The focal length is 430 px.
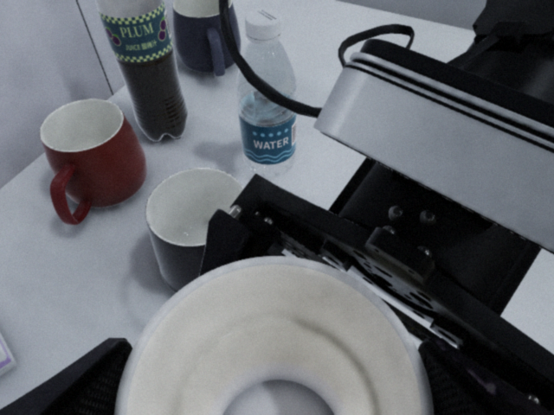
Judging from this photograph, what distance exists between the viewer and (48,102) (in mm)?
506

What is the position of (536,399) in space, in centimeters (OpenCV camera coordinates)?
(8.1, 6.0, 13.2)

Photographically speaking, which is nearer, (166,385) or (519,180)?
(519,180)

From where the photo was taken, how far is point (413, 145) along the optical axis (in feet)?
0.291

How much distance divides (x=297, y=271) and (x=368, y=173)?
63mm

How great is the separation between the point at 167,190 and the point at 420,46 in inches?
18.80

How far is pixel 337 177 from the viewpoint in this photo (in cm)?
48.2

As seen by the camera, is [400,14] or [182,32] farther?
[400,14]

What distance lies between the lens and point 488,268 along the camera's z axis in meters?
0.136

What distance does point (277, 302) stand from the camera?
0.132 meters

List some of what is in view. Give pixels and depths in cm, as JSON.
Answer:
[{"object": "red cup", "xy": [86, 157], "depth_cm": 39.9}, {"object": "dark drink bottle", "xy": [149, 70], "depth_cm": 43.7}]

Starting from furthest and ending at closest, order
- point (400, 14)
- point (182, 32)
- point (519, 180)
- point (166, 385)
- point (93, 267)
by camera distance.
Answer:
point (400, 14)
point (182, 32)
point (93, 267)
point (166, 385)
point (519, 180)

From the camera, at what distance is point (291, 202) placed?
17.0 cm

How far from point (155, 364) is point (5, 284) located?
14.54 inches

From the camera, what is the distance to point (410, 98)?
8.9 cm

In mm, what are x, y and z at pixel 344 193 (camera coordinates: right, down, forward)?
(26, -6, 167)

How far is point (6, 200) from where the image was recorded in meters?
0.468

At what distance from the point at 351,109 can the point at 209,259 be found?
91 mm
